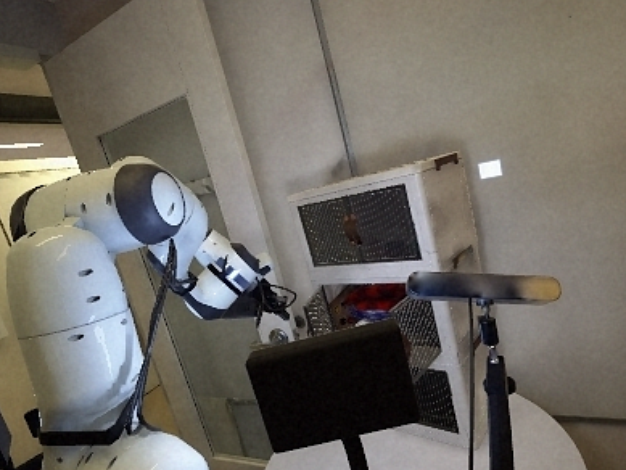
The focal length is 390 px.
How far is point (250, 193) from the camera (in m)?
1.456
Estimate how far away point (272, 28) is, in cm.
139.3
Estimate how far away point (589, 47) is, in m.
1.039
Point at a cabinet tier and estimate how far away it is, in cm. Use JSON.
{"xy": [436, 222], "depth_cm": 98.6}
